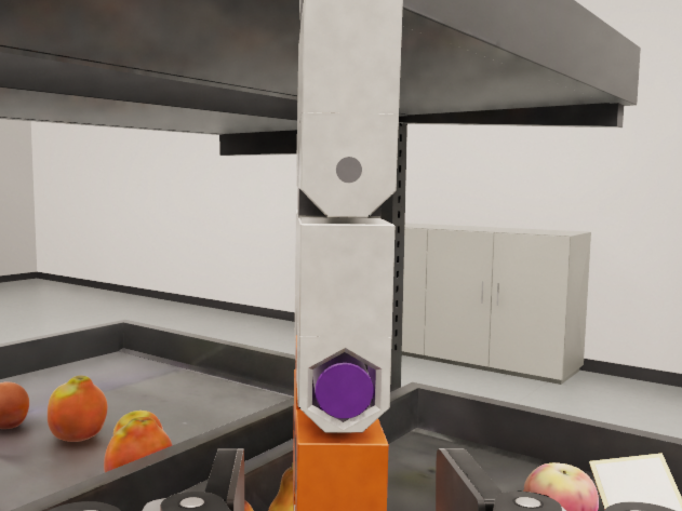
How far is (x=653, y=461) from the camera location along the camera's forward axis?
0.90m

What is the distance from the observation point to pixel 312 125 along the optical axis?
0.508 feet

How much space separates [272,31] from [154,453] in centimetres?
59.2

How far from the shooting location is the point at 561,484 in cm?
82.6

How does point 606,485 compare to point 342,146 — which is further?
point 606,485

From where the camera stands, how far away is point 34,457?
3.277 feet

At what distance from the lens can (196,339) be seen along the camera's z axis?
1.50 meters

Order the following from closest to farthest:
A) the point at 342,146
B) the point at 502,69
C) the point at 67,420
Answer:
the point at 342,146, the point at 502,69, the point at 67,420

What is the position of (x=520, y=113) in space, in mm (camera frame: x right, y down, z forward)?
(253, -201, 992)

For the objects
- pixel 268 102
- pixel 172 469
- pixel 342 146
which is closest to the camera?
pixel 342 146

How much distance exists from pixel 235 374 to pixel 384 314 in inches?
51.91

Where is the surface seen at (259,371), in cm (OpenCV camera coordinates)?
(-16.9, 24.0, 139.4)

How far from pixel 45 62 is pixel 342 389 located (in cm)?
63.2

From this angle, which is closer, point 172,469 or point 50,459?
point 172,469

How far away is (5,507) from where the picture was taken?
84.4 cm

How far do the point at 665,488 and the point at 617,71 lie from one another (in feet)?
1.68

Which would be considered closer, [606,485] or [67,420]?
[606,485]

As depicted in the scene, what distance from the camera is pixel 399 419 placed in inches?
44.37

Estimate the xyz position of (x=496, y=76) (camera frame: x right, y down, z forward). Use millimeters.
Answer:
(155, -180, 699)

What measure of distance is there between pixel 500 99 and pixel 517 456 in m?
0.55

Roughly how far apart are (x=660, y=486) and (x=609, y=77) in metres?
0.50

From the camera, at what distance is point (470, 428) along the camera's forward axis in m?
1.13

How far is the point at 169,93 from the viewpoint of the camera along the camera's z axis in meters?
0.81
